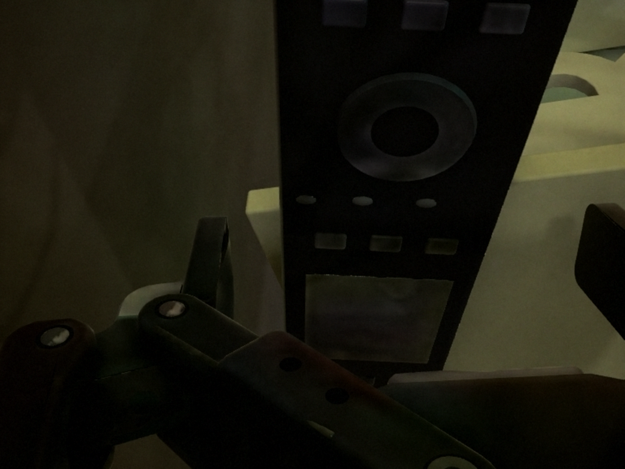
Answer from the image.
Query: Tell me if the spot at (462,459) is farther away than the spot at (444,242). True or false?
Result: false
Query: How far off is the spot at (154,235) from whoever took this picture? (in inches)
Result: 12.7
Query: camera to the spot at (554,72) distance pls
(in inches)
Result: 8.7
